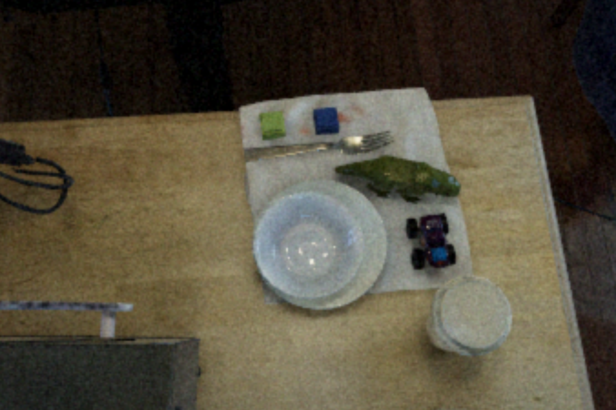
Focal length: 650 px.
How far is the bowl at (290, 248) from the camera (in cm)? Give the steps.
Actual span ≈ 13.8 cm
Opposite edges: (253, 245), (364, 245)
Span in pixels = 364 - 253 = 111 px
Depth = focal length * actual span / span in pixels = 650 * 13.8 / 111 = 80.8 cm
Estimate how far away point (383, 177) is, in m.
0.82
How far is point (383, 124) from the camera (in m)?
0.90
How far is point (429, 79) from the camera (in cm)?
195.7
